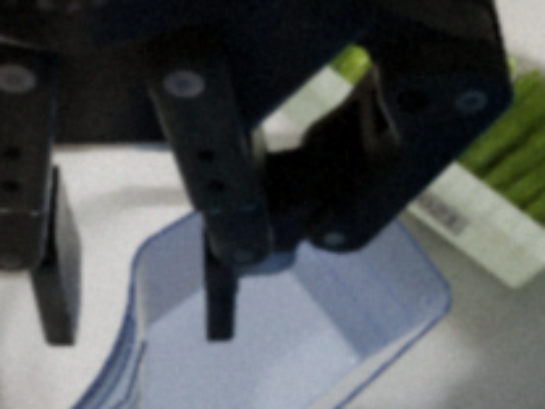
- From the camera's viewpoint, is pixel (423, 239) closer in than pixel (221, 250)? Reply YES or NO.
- NO.
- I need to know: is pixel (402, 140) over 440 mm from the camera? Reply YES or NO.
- NO.
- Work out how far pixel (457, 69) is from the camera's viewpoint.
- Approximately 169 mm.
